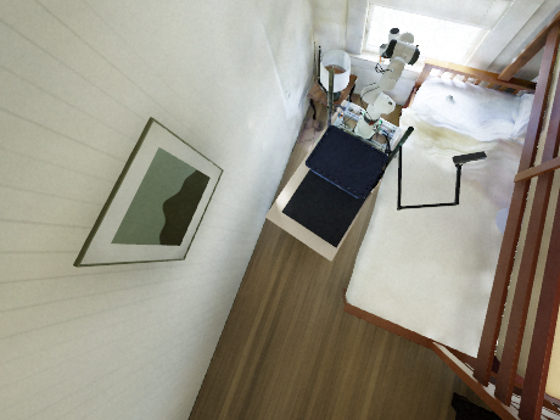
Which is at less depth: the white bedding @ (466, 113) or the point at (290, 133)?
Closer: the white bedding @ (466, 113)
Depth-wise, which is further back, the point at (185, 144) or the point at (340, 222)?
It would be the point at (340, 222).
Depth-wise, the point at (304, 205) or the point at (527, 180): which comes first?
The point at (527, 180) is closest.
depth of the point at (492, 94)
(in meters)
About 2.0 meters from the camera.
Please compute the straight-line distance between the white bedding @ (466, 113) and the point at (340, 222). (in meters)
Roughly 1.4 meters.
